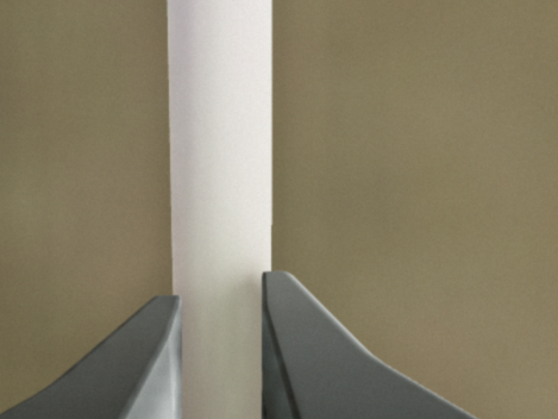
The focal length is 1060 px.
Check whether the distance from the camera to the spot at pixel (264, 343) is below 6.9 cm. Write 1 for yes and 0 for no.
0
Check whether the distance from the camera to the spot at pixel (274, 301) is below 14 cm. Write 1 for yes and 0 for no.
1
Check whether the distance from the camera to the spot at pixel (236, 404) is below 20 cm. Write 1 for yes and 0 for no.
1
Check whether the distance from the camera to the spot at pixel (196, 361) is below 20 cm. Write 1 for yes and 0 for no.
1
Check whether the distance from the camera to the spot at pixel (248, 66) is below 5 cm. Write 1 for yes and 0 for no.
0
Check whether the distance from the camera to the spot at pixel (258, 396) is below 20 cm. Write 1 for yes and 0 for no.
1
